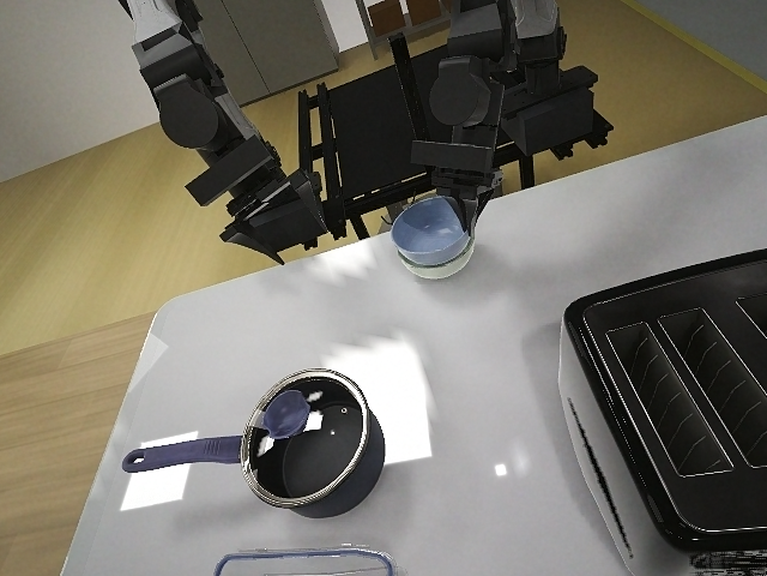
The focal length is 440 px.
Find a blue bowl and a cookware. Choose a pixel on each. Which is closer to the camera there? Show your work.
Blue bowl: at (441, 232), depth ≈ 74.0 cm
Cookware: at (293, 462), depth ≈ 48.4 cm
Depths: 48.4 < 74.0
Closer to the camera: cookware
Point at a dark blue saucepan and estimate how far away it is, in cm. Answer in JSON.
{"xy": [367, 474], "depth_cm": 51.0}
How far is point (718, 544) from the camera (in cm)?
28.6
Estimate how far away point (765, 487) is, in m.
0.293
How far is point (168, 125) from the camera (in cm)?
43.9
